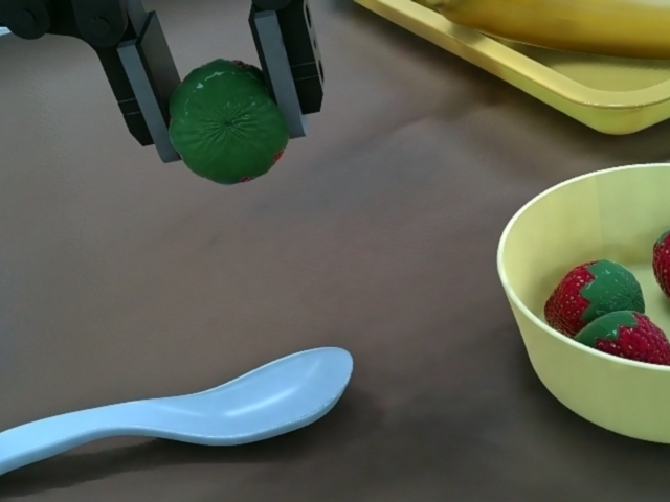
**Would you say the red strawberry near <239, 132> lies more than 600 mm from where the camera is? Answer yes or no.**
No.

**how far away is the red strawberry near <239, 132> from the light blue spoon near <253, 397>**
I'd say 137 mm.

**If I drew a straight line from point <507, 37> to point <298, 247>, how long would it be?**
Estimated: 194 mm.

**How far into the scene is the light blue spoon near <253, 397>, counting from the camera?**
353 mm.

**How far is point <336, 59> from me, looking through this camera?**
Point <336, 59> sits about 610 mm away.

